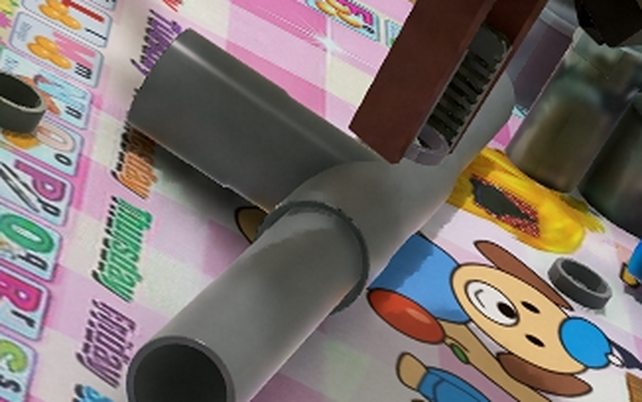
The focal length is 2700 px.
[request] In the actual world, point <316, 14> is how far from the gray coupling seen at <548, 158>?
a) 115 millimeters
b) 67 millimeters
[reply] a)
[request] In the actual world, point <566, 105> is how far from point <329, 351>?
a) 382 millimeters
b) 165 millimeters
c) 251 millimeters
d) 108 millimeters
[reply] c)
[request] In the actual world, point <442, 8> is how far from point <457, 22>?
[reply] 7 millimeters.
[request] In the actual world, point <282, 259> is how far from point <22, 123>?
a) 112 millimeters
b) 214 millimeters
c) 58 millimeters
[reply] a)
